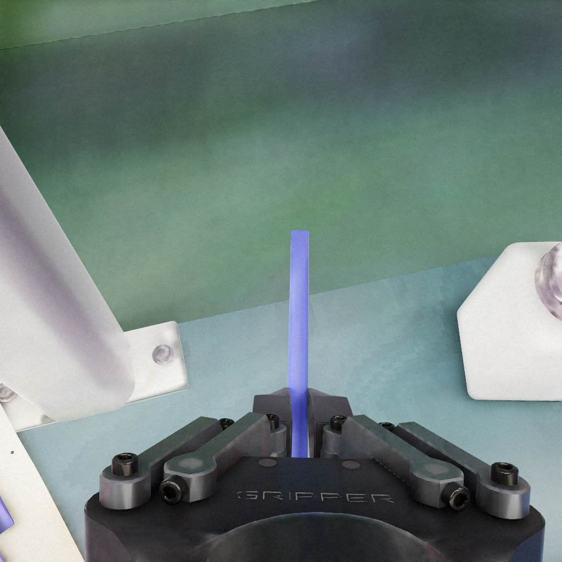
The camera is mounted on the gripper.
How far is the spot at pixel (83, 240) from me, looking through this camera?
13.9 inches.

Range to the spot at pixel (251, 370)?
12.4 inches.

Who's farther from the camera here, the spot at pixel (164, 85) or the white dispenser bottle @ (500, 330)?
The spot at pixel (164, 85).

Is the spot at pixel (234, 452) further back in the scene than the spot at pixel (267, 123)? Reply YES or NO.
NO.

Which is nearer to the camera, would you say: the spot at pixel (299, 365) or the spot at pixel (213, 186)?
The spot at pixel (299, 365).

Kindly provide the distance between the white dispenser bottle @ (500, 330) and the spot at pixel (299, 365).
4.1 inches.

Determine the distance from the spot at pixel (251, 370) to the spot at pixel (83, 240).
5.4 inches.

